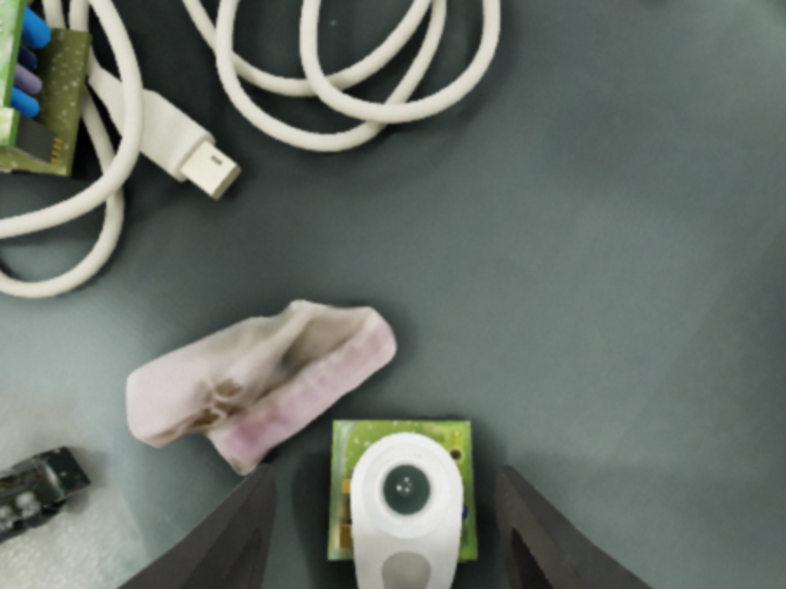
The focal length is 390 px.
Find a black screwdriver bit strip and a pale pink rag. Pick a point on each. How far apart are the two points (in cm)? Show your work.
Black screwdriver bit strip: at (42, 480), depth ≈ 10.8 cm
Pale pink rag: at (326, 358), depth ≈ 11.0 cm
Offset in the image plane ≈ 8.5 cm
Depth offset = 11.0 − 10.8 = 0.2 cm
Total distance = √(offset in the image plane² + depth offset²) = √(8.5² + 0.2²) = 8.5 cm
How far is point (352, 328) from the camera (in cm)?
10.8
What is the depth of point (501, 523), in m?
0.104
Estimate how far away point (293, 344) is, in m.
0.106
